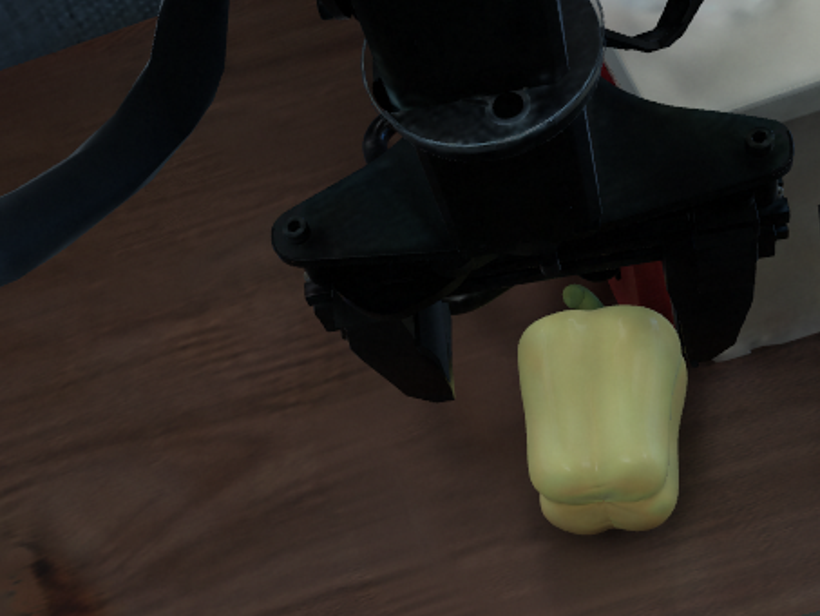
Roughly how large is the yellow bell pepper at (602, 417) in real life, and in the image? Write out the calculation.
True span ≈ 6.3 cm
Edge pixels: (602, 303), (602, 532)
Span in pixels = 532 - 303 = 229 px
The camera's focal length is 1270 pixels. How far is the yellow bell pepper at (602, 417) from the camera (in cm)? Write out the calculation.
Distance from the camera = focal length · true span / span in pixels = 1270 · 6.3 / 229 = 34.9 cm
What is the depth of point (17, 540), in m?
0.404
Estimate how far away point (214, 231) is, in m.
0.479
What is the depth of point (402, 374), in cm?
28.3
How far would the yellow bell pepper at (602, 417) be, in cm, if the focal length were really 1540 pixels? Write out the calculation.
Distance from the camera = focal length · true span / span in pixels = 1540 · 6.3 / 229 = 42.4 cm
